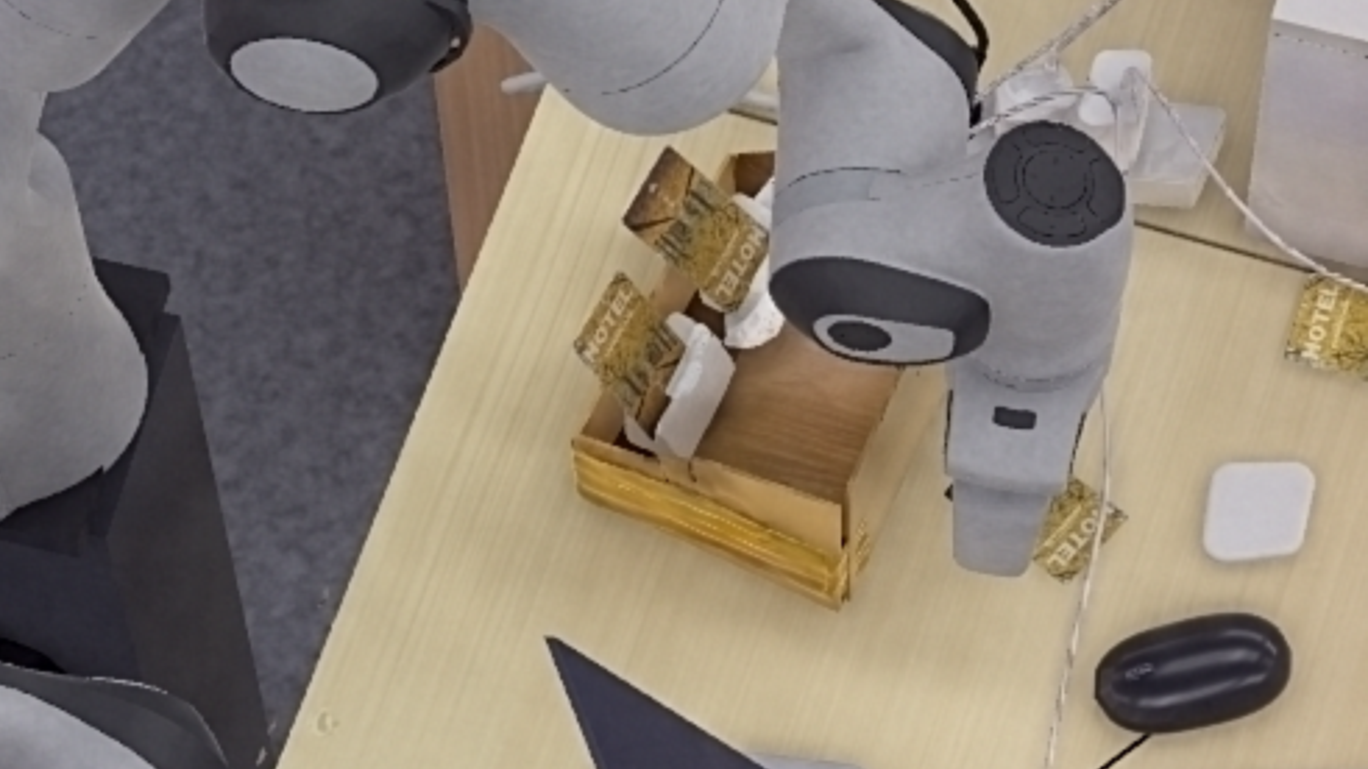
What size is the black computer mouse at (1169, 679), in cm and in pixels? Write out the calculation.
Actual span ~ 10.7 cm
Edge pixels: (1095, 698), (1292, 649)
Span in the image = sqrt((1292 - 1095)**2 + (698 - 649)**2) = 203 px
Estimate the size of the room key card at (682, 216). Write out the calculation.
Actual span ~ 8.4 cm
Edge pixels: (643, 182), (754, 278)
Span in the image = sqrt((754 - 643)**2 + (278 - 182)**2) = 147 px
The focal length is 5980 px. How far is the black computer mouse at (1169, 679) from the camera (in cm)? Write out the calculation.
Depth = focal length * actual span / span in the image = 5980 * 10.7 / 203 = 315.2 cm
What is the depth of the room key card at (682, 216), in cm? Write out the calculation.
Depth = focal length * actual span / span in the image = 5980 * 8.4 / 147 = 341.7 cm
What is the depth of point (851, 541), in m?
3.125
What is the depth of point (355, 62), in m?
2.663
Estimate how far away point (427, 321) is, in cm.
411.7
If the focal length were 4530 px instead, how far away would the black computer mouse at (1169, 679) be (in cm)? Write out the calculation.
Depth = focal length * actual span / span in the image = 4530 * 10.7 / 203 = 238.8 cm
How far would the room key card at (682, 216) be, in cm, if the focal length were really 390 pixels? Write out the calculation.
Depth = focal length * actual span / span in the image = 390 * 8.4 / 147 = 22.3 cm
